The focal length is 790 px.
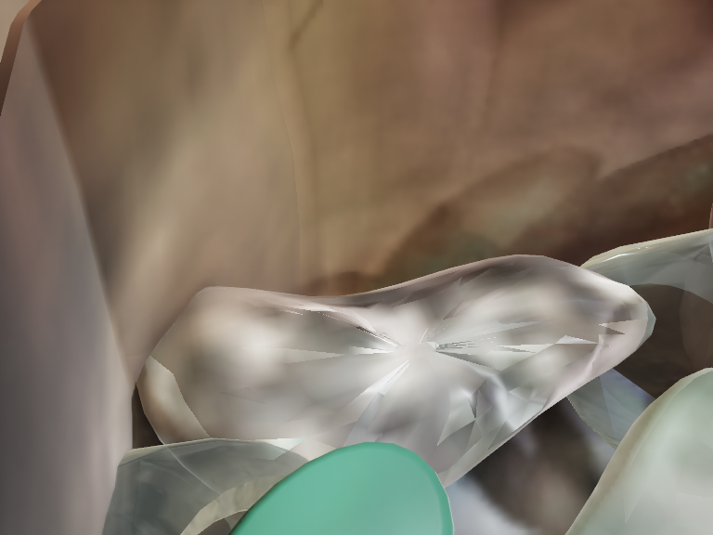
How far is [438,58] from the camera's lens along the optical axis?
166 millimetres

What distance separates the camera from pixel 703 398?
98 mm

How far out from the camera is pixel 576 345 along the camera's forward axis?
0.142 metres

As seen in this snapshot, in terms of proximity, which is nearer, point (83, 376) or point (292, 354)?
point (83, 376)

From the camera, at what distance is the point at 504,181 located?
0.201 meters

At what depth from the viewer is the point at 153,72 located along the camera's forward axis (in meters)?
0.108

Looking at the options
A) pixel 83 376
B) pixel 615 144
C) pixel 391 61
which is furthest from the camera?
pixel 615 144

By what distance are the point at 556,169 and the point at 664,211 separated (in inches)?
1.64

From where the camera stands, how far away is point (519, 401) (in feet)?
0.462

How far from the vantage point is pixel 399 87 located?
6.70 inches

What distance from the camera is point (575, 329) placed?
0.145m

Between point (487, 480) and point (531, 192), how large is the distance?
78 millimetres

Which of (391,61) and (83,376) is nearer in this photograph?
(83,376)

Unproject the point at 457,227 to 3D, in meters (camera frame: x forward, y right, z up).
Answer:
(0.213, 0.027, 0.011)

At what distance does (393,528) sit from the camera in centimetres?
7.3

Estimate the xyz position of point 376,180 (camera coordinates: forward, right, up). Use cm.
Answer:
(19.3, 0.5, 2.1)

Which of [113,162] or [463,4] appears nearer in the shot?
[113,162]

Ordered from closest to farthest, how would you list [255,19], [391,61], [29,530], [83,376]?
1. [29,530]
2. [83,376]
3. [255,19]
4. [391,61]

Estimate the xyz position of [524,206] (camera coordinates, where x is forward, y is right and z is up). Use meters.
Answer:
(0.209, 0.045, 0.016)

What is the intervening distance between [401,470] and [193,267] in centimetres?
8.3

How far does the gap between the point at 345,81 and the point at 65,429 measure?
0.099m

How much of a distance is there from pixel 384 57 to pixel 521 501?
0.314 ft
